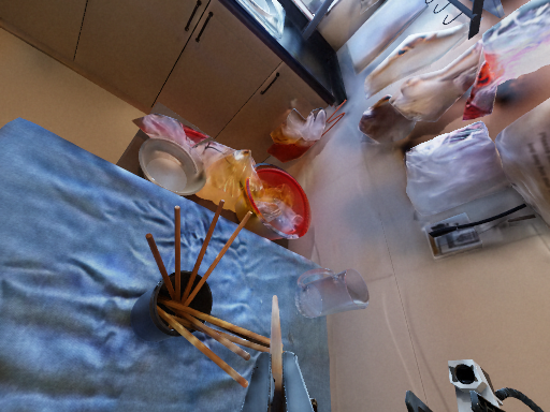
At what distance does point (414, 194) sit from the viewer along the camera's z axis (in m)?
0.673

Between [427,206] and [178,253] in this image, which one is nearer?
[178,253]

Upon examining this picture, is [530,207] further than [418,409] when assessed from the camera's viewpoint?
Yes

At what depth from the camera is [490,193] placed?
589 millimetres

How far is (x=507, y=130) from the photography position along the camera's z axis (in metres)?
0.468

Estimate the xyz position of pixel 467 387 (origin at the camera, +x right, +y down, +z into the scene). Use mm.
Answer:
(226, 213, 295)

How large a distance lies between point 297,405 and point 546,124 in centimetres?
54.9

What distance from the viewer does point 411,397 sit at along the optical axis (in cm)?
25.8

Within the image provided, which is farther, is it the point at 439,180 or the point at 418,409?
the point at 439,180

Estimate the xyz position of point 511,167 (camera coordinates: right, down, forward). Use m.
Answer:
(0.471, -0.076, 0.500)

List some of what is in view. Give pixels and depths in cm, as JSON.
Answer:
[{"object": "white hanging bag", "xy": [460, 177], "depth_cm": 57.4}, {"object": "wooden chopstick", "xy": [230, 326], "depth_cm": 30.2}, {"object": "clear glass mug", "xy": [349, 284], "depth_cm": 59.3}]

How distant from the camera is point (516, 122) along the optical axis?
1.494 ft

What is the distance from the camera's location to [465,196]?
0.609 meters

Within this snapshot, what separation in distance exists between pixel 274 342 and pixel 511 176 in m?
0.634

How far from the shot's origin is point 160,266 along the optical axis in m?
0.275

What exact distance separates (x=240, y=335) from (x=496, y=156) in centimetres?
62.8

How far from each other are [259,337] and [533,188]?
55.0cm

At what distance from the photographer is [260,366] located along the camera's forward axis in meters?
0.088
